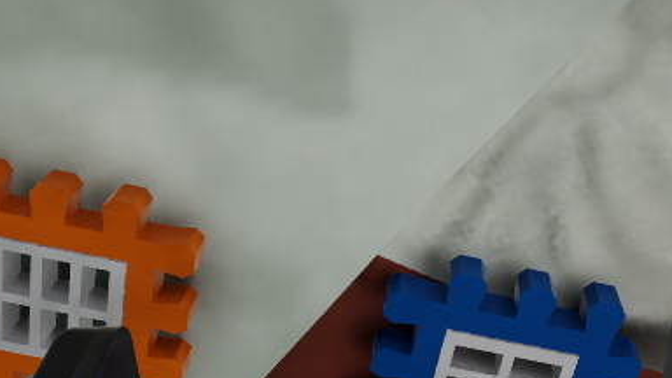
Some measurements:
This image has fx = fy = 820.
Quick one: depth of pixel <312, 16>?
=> 5.2 inches
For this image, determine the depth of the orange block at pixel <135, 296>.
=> 6.0 inches
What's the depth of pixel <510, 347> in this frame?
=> 5.8 inches
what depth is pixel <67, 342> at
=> 3.2 inches
